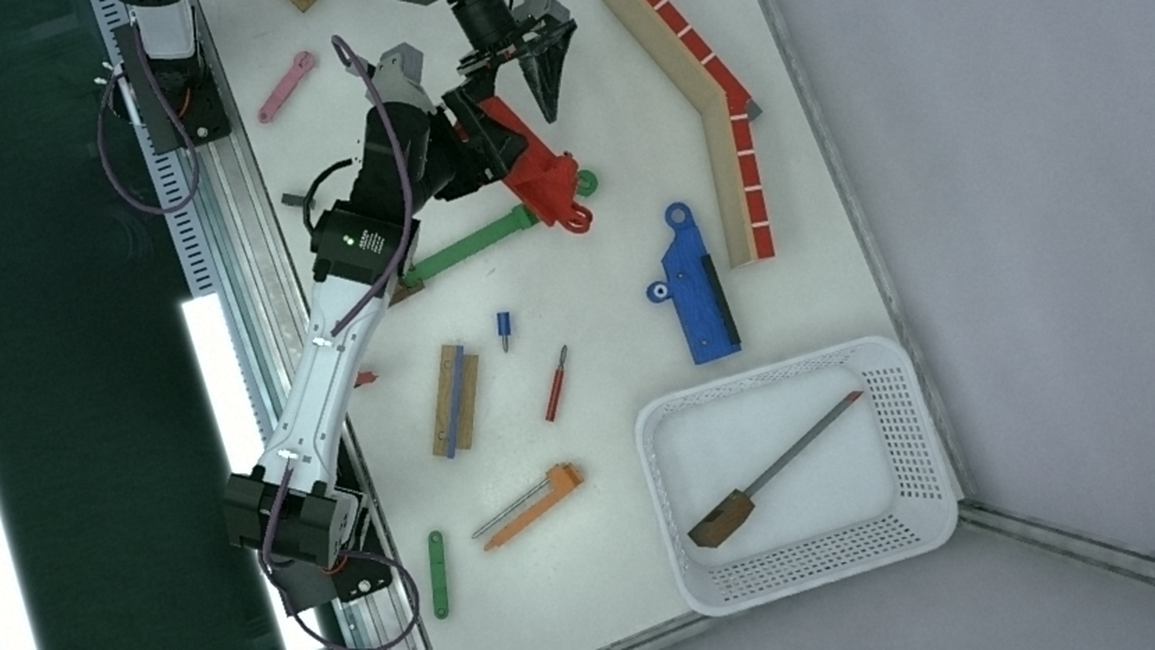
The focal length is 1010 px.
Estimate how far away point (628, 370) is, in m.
1.31
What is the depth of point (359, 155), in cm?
133.0
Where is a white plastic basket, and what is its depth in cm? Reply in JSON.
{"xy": [832, 494], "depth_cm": 129.9}
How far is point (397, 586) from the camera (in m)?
1.27
